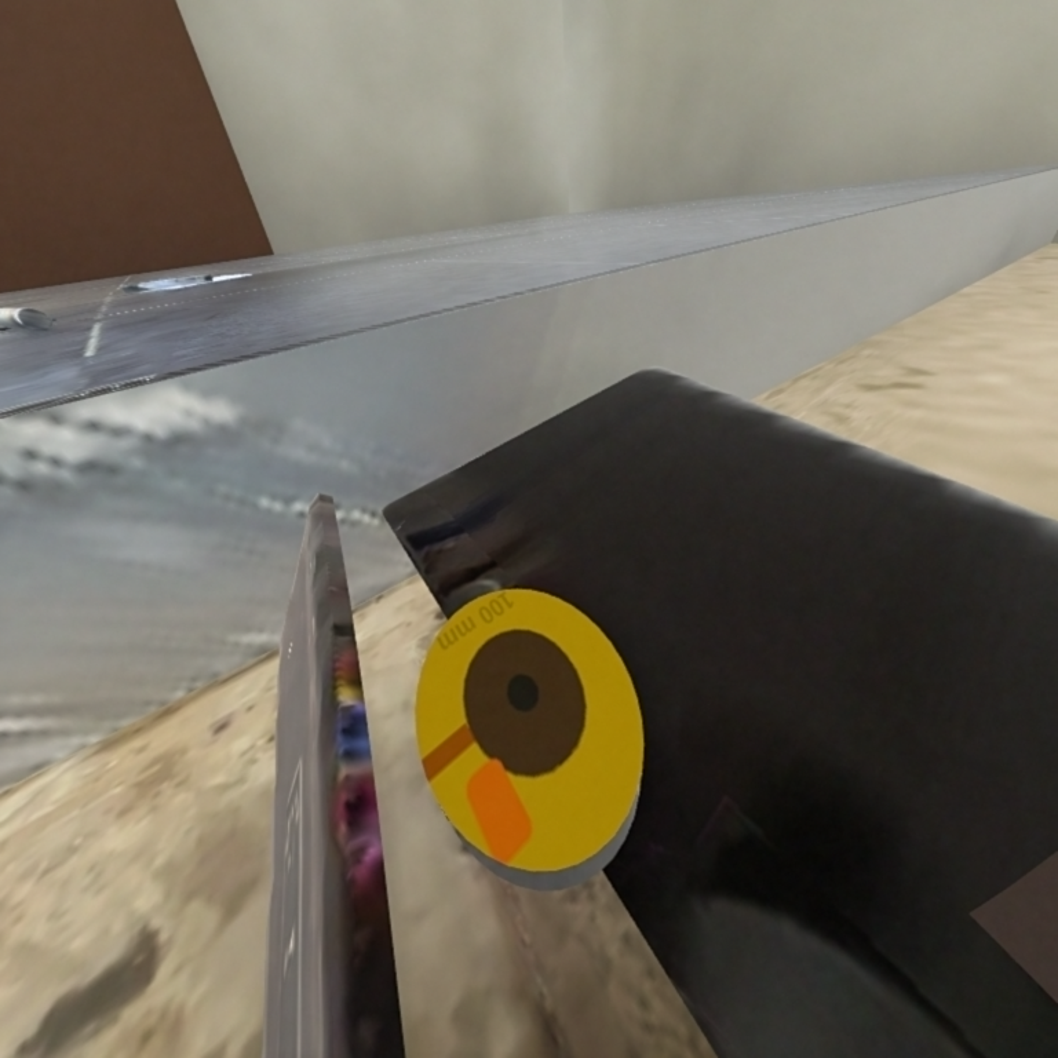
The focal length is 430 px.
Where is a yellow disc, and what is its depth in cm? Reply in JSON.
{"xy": [542, 779], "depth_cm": 9.4}
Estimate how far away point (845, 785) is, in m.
0.10
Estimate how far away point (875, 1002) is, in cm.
7.8
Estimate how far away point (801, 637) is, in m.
0.14
